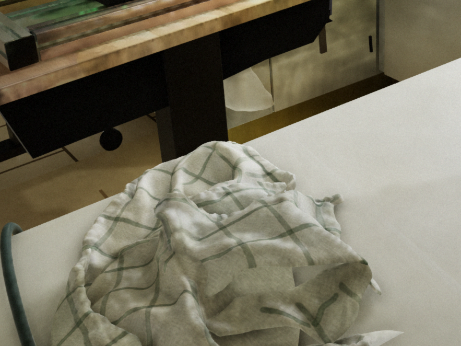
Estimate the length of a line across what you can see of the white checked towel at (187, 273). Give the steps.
Physical size ≈ 21.3 cm
Opposite edges: (69, 273), (371, 273)
Size in pixels = 371 - 69 = 302 px
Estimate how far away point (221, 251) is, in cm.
45.7
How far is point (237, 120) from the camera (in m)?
2.143
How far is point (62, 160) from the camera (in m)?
2.172
